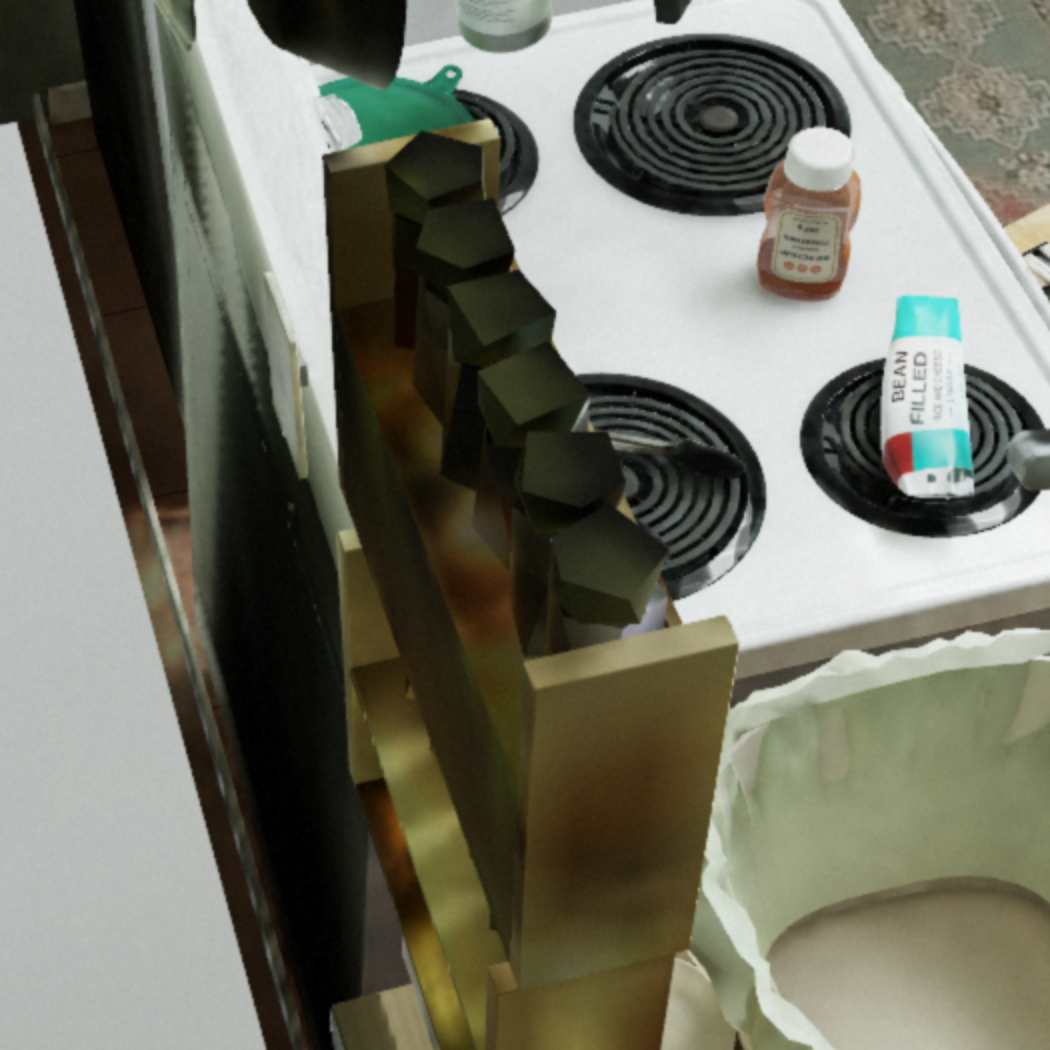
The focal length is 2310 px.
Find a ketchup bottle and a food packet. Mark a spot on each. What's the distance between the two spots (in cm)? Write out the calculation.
Ketchup bottle: pixel (809, 245), depth ≈ 190.0 cm
Food packet: pixel (911, 369), depth ≈ 181.5 cm
Offset across the image ≈ 12.5 cm
Depth offset = 190.0 − 181.5 = 8.5 cm
Distance = √(offset across the image² + depth offset²) = √(12.5² + 8.5²) = 15.1 cm
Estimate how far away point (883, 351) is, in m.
1.906
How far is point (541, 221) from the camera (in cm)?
202.9
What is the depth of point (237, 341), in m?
2.012
